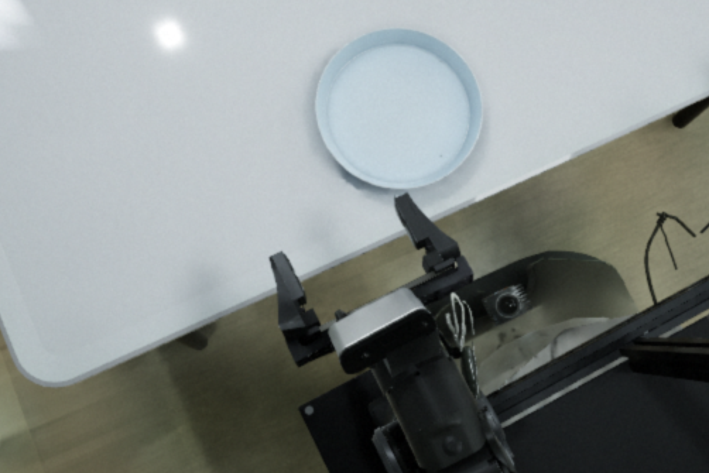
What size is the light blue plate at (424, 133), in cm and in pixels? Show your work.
Physical span ≈ 18.0 cm
Opposite edges: (339, 49), (458, 167)
Span in the image = √((458 - 339)² + (167 - 49)²) = 168 px
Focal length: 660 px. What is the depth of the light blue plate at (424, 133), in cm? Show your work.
Distance = focal length · physical span / span in the image = 660 · 18.0 / 168 = 70.7 cm
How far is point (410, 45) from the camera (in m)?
0.73
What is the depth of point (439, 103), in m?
0.72
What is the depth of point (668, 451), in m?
0.75
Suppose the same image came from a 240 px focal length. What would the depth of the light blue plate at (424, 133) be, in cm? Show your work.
Distance = focal length · physical span / span in the image = 240 · 18.0 / 168 = 25.7 cm
